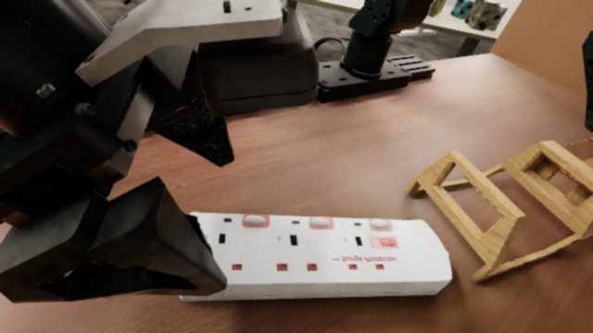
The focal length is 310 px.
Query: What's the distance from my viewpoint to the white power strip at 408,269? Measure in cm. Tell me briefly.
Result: Close to 24.6 cm.
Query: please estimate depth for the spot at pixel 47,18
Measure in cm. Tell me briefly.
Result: Approximately 10.1 cm.
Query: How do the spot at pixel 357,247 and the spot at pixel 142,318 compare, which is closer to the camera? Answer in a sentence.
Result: It's the spot at pixel 142,318.
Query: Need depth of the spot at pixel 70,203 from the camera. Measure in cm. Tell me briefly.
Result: Somewhere near 10.7 cm.
